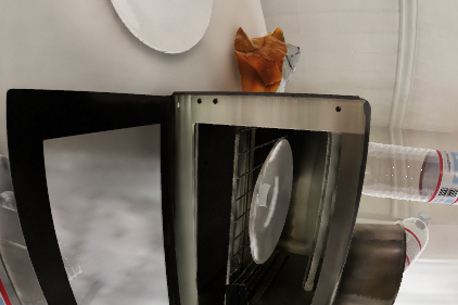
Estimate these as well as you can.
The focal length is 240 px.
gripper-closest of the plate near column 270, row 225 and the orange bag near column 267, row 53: the plate
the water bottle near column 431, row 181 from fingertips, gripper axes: right: 22 cm, up: 3 cm, forward: 8 cm
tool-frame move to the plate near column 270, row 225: right: 7 cm, down: 7 cm, forward: 22 cm
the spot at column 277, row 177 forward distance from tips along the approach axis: 23 cm
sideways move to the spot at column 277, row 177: right: 7 cm
